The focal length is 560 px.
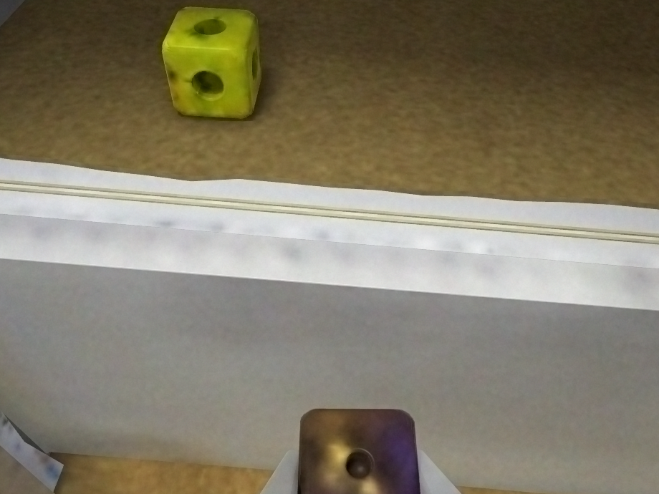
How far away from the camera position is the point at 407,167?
245 millimetres

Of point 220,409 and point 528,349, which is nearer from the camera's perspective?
point 528,349

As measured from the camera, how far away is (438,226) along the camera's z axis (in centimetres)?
22.6

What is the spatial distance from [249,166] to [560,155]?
140 mm

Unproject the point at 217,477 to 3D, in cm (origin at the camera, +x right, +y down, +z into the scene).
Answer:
(-7.9, 16.2, 39.7)

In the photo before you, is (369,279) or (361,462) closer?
(361,462)

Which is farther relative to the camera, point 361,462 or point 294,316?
point 294,316

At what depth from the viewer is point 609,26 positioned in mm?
332

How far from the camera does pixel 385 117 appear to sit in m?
0.268

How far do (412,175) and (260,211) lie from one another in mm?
67

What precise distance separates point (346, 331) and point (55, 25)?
241 mm

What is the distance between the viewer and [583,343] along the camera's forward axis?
0.735 feet

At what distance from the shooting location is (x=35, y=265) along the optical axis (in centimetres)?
21.1

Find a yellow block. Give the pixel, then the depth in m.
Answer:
[231,76], 0.245 m

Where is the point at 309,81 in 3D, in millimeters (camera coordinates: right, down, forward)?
(-10, -85, 286)

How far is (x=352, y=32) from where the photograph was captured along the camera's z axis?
12.54 inches

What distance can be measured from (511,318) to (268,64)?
179mm

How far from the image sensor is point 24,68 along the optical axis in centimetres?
28.7
